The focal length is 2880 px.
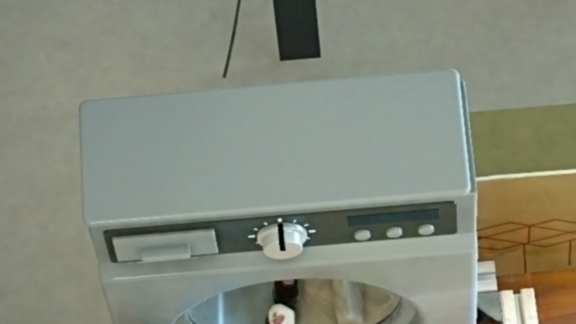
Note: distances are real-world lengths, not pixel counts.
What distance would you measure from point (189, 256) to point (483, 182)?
46.2 cm

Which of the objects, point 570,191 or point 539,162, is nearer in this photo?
point 570,191

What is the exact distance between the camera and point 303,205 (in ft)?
9.288

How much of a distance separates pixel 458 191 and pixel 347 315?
0.370m

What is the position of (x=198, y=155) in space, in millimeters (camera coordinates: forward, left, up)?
(2864, 89, 7)

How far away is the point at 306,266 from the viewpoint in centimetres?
291.4

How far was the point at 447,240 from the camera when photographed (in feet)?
9.546

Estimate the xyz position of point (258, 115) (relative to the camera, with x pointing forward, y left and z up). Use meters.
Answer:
(2.880, 0.029, 0.046)

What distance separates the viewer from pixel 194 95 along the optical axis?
9.502 feet

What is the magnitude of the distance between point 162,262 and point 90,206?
0.115 metres

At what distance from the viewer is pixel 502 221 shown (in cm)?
328.7

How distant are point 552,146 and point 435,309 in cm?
59.2

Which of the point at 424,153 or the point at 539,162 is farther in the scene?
the point at 539,162

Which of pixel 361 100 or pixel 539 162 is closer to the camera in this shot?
pixel 361 100

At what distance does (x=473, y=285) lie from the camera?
297.7 centimetres

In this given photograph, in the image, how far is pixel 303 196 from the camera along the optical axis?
9.299ft

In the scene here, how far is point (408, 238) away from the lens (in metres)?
2.904
